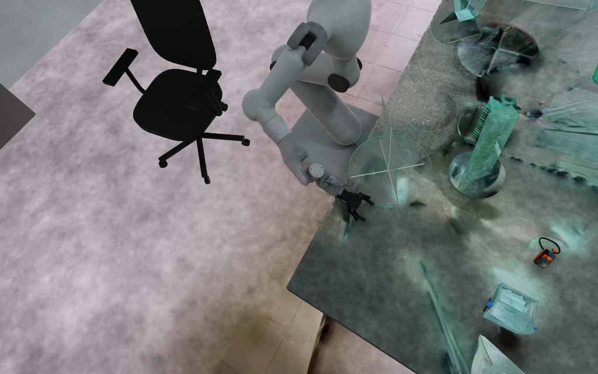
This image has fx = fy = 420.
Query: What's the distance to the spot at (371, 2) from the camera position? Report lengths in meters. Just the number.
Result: 1.59
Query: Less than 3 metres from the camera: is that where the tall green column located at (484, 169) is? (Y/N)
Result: Y
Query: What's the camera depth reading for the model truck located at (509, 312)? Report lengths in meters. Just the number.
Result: 1.25
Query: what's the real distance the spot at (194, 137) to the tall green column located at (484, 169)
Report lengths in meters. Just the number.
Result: 1.57
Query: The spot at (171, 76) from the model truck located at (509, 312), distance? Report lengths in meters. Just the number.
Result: 2.23
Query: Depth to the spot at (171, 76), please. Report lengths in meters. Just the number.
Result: 2.59
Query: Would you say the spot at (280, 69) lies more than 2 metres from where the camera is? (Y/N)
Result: N
